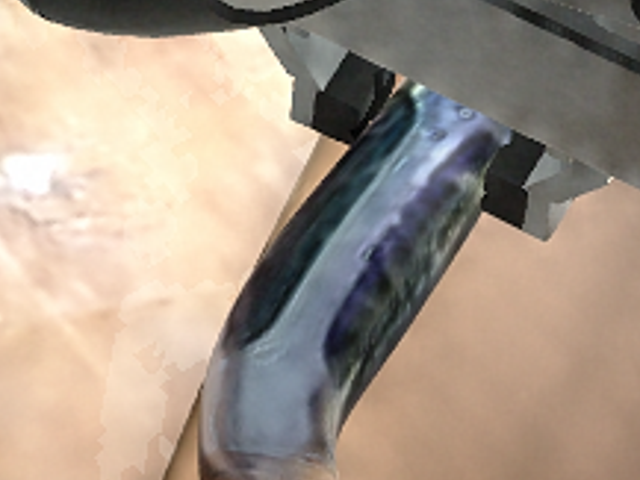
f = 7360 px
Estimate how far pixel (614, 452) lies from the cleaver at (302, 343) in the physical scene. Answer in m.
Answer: 0.13 metres
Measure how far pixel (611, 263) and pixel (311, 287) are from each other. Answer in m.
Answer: 0.14 metres
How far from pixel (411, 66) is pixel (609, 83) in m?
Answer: 0.05 metres
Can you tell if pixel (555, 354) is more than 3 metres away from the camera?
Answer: No
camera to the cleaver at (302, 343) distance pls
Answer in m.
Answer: 1.40 metres
